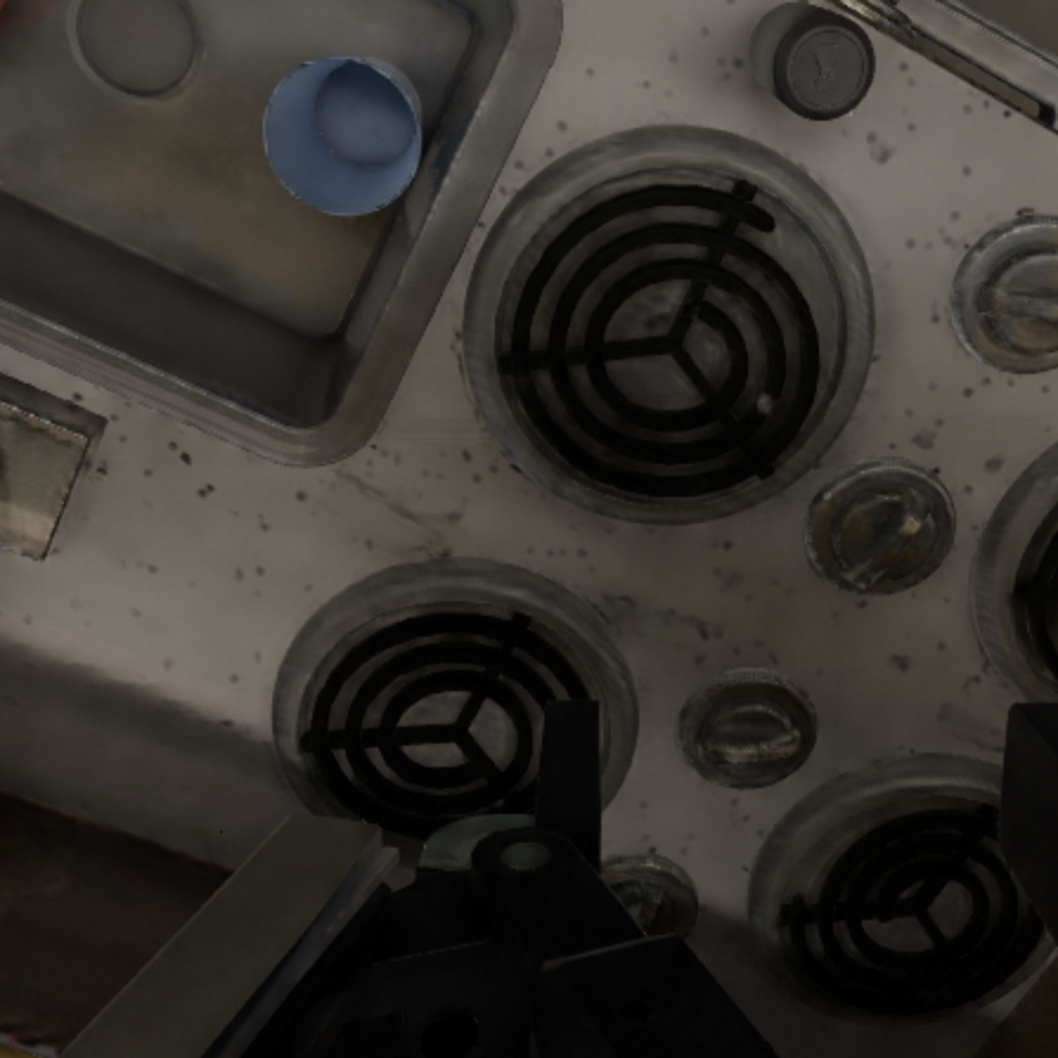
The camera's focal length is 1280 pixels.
further back: the dark grey cylinder or the blue cup at pixel <342, 128> - The blue cup.
estimated width of the stove knob at pixel <874, 547> - 36 mm.
